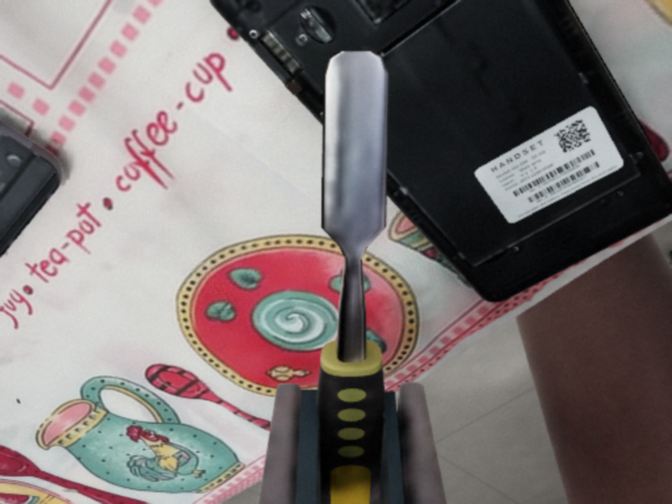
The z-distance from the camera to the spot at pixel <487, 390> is 62 inches.
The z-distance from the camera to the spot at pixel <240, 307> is 10 inches.
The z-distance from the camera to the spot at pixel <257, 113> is 8 inches.
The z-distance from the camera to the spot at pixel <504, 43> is 7 inches.
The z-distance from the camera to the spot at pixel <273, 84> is 8 inches.
